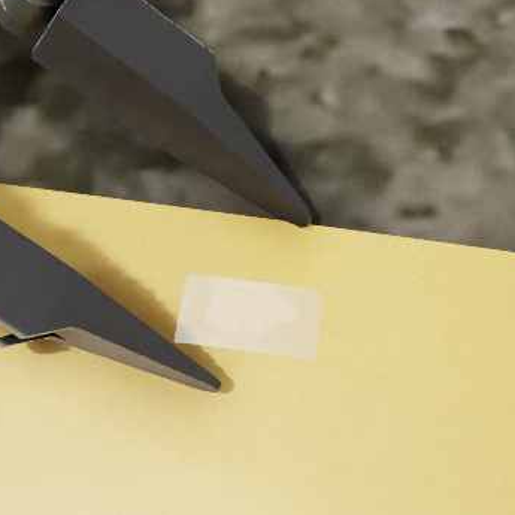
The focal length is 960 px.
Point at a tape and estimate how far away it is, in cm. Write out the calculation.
Location: (281, 312)
Edges: (180, 307), (319, 325)
Size in the image = √((319 - 180)² + (325 - 307)²) = 140 px
Real size ≈ 2.6 cm
Distance = focal length × real size / size in the image = 960 × 2.6 / 140 = 17.8 cm
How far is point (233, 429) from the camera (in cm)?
16.9
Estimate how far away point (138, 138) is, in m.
0.196
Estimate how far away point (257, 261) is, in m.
0.183
